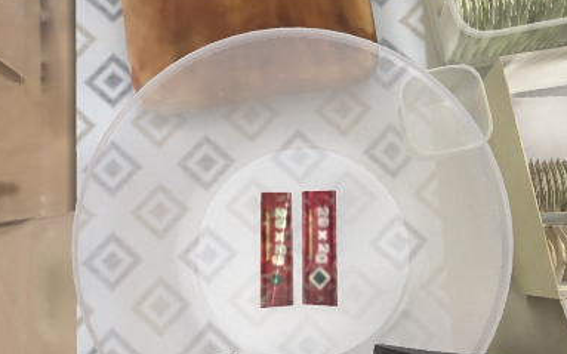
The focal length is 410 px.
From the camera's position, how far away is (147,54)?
34.2 cm

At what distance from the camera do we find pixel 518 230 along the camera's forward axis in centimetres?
27.1

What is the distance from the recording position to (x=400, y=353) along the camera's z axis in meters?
0.076

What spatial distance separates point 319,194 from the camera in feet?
1.040

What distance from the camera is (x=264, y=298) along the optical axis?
0.300 m

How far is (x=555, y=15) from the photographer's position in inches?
11.77

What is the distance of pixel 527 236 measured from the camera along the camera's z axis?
258 millimetres

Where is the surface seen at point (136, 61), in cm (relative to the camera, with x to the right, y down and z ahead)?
(-10.7, -8.2, 34.2)

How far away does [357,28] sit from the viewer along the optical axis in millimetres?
331
